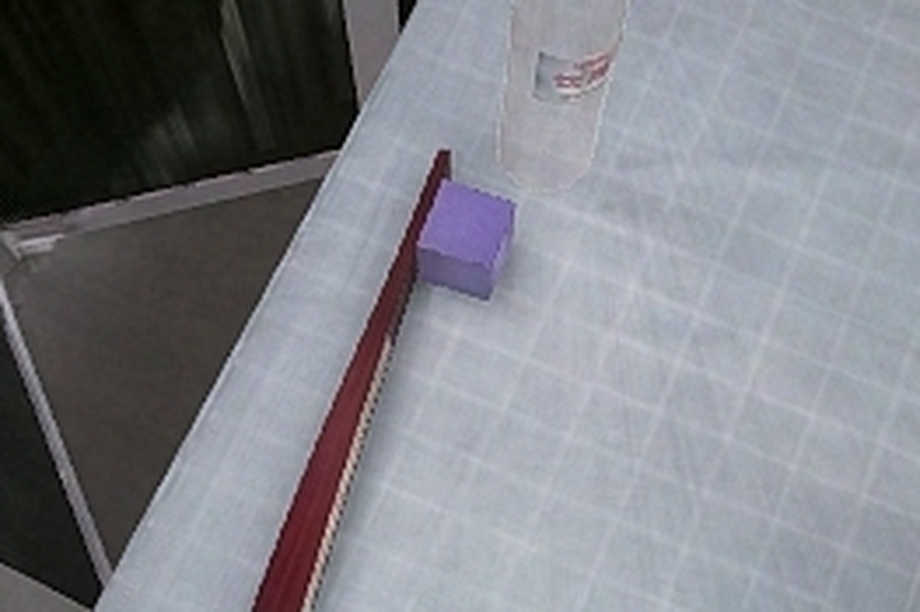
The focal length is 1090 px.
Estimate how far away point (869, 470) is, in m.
0.716
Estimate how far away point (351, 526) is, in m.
0.687
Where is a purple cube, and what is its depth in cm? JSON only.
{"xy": [466, 222], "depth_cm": 69.9}
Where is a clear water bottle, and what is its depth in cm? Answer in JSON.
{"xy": [543, 127], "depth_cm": 68.2}
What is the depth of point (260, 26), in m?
1.254
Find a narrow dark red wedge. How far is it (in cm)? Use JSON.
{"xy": [306, 526], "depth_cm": 64.8}
